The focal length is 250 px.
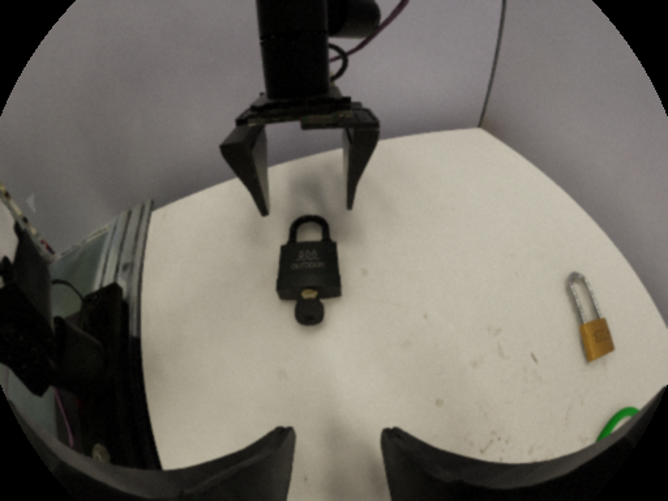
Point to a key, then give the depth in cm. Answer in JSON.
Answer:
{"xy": [315, 305], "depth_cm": 20.1}

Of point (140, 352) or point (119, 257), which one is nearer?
point (140, 352)

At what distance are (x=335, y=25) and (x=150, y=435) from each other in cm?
40.3

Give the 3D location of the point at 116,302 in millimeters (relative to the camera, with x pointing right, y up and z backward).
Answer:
(-232, -55, -189)

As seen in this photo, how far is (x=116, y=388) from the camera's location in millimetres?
135

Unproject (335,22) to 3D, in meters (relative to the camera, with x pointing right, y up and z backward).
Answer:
(0.002, 0.203, -0.155)

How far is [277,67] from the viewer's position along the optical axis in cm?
15.1

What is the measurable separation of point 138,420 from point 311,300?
0.21 meters

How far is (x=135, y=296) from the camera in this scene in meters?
0.22

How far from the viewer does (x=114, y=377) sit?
0.14 m

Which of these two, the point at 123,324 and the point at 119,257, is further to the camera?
the point at 119,257

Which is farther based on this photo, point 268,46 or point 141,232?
point 141,232

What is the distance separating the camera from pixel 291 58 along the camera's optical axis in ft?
0.48

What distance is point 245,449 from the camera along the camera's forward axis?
2.44 inches

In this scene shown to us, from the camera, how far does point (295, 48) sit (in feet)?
0.46

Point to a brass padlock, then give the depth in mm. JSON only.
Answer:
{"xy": [599, 335], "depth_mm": 149}

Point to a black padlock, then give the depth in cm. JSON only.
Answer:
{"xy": [305, 265], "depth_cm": 21.5}

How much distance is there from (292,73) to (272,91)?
1.00 inches

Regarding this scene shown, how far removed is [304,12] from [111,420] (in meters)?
0.36

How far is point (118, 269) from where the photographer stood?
0.837ft
